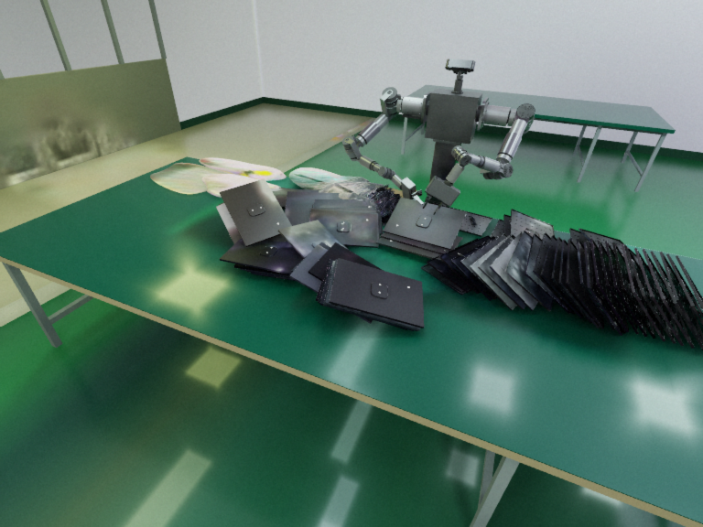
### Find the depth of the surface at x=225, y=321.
148 cm.

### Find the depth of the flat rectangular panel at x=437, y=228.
196 cm.

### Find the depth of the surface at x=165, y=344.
238 cm.

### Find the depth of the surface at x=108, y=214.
218 cm.

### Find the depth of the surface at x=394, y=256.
190 cm.

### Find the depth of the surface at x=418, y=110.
228 cm.

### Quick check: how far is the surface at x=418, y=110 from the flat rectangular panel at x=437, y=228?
80 cm.

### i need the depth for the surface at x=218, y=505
163 cm.

